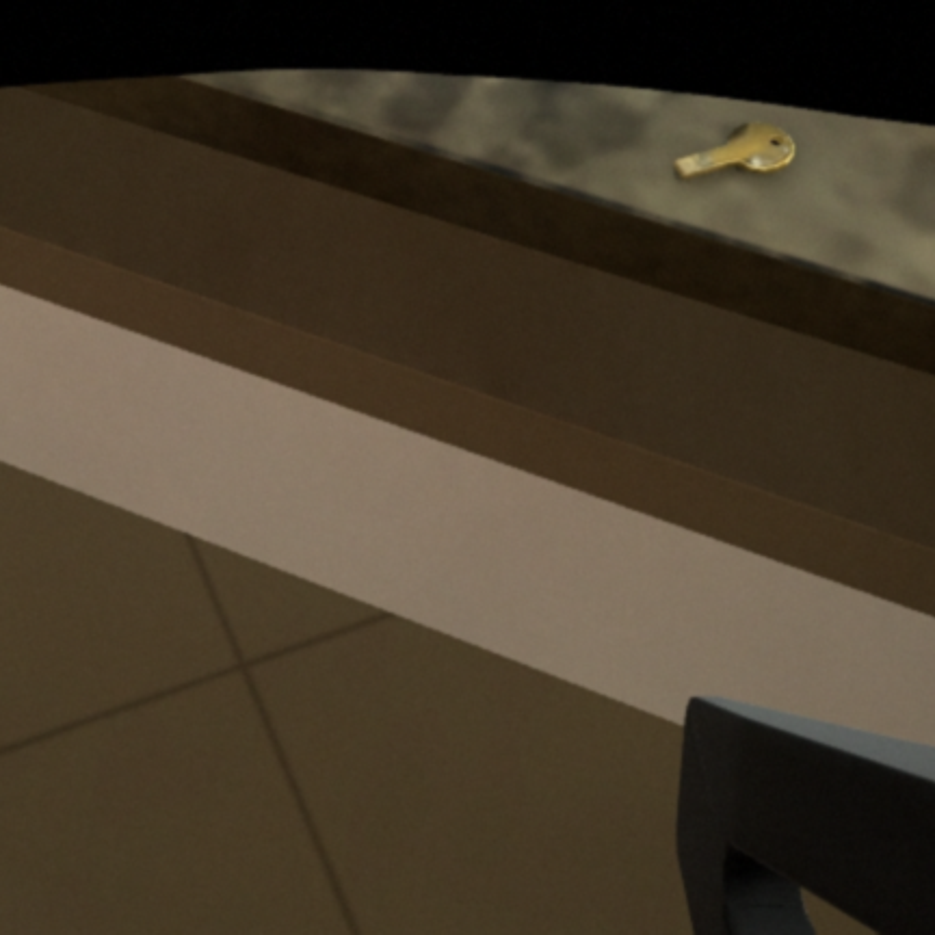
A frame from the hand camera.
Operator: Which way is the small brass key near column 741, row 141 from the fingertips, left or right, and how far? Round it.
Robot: 5 inches right or so.
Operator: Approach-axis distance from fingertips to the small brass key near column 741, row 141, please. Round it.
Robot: 13 inches ahead.
